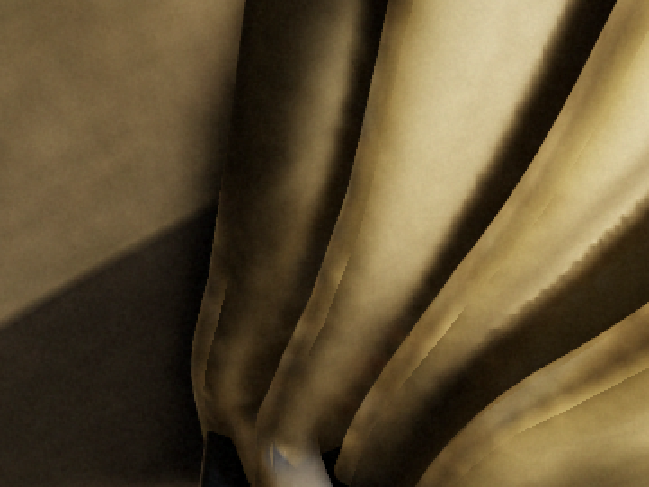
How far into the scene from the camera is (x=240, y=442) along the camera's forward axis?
115 millimetres

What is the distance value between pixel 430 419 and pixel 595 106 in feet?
0.160

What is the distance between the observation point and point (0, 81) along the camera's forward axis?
0.080 m

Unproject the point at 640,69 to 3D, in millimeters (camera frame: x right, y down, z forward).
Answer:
(23, -13, 67)

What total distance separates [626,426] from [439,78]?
0.118 feet

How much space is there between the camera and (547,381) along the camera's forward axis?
0.281ft

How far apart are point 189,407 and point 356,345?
0.104 feet

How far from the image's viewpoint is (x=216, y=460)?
117 millimetres

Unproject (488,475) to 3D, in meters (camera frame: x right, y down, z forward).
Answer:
(0.017, 0.023, 0.093)

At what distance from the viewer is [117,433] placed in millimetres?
122

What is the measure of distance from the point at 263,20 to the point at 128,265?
0.035 meters

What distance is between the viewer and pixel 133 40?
3.22 inches

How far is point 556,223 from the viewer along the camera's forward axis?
3.05 inches

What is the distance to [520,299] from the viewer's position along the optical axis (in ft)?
0.285

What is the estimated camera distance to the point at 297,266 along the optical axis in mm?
102

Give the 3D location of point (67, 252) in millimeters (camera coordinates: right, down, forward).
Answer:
(-27, 1, 97)
